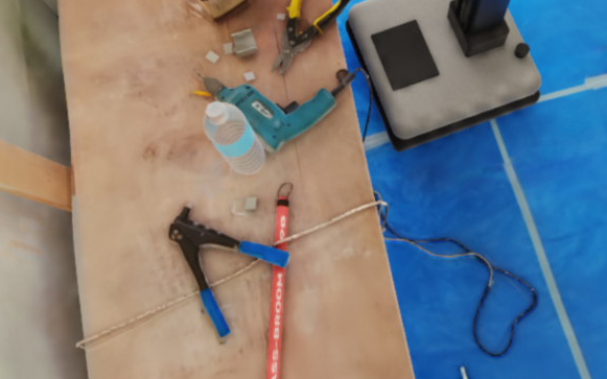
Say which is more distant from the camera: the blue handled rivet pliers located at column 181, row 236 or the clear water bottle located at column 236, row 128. the blue handled rivet pliers
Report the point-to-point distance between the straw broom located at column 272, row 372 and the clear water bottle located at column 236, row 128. 0.45 m
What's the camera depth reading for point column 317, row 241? 1.21 m
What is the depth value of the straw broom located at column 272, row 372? 1.13 m
